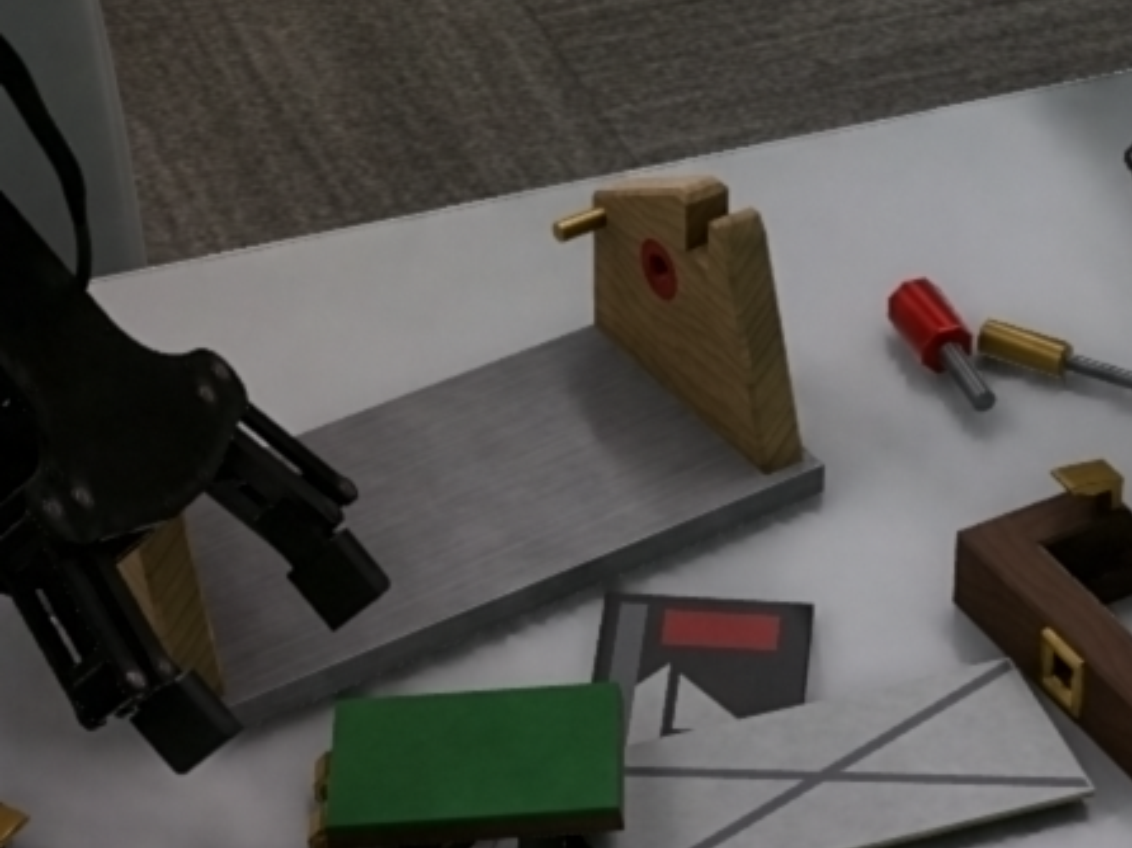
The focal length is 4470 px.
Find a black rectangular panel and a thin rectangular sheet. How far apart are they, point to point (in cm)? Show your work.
Black rectangular panel: pixel (737, 656), depth ~ 116.4 cm
Thin rectangular sheet: pixel (762, 803), depth ~ 111.4 cm
Difference in the image plane ~ 3.6 cm
Depth difference = 116.4 - 111.4 = 5.0 cm
Distance = sqrt(difference in the image plane**2 + depth difference**2) = sqrt(3.6**2 + 5.0**2) = 6.2 cm
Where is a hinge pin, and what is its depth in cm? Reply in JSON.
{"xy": [1052, 351], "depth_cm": 127.1}
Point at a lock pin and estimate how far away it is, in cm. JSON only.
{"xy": [945, 346], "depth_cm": 126.7}
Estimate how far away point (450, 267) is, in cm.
130.8
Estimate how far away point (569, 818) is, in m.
1.078
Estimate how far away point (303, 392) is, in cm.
125.6
